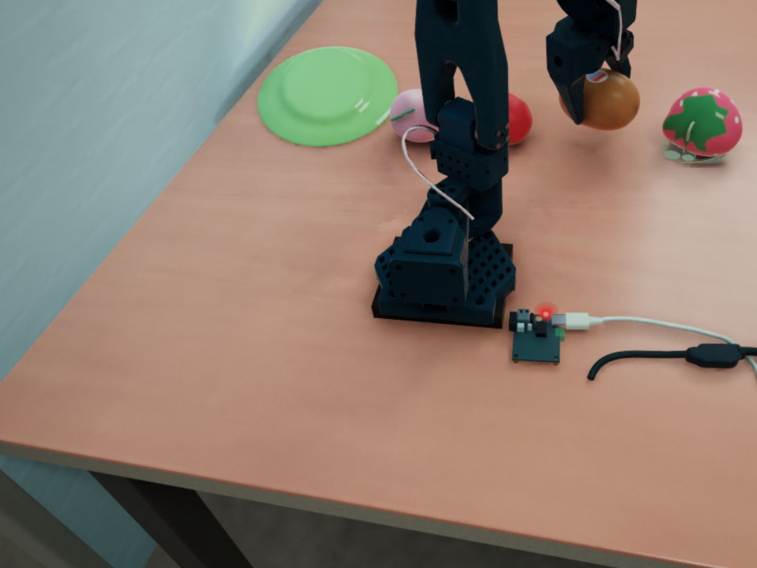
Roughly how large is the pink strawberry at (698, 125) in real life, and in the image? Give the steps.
Physical size ≈ 6.8 cm
Opposite edges: (665, 117), (741, 135)
Size in pixels = √((741 - 665)² + (135 - 117)²) = 78 px
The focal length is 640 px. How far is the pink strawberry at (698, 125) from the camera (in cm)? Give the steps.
Depth = focal length × physical size / size in pixels = 640 × 6.8 / 78 = 55.8 cm
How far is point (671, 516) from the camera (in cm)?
37.2
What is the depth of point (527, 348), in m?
0.458
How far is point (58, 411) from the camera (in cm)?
45.5
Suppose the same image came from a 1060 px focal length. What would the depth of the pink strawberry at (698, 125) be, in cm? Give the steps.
Depth = focal length × physical size / size in pixels = 1060 × 6.8 / 78 = 92.4 cm
